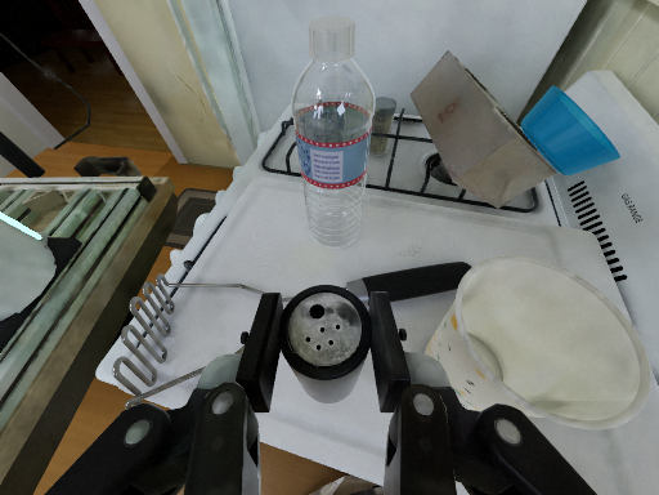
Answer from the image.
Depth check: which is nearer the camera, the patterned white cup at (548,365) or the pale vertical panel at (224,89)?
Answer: The patterned white cup.
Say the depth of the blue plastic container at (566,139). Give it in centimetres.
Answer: About 29.4 cm.
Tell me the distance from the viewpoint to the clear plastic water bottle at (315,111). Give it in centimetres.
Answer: About 16.8 cm.
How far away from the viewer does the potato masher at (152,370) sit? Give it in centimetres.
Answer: About 20.8 cm.
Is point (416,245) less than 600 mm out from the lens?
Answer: Yes.
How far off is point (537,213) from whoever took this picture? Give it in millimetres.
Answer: About 377 mm.
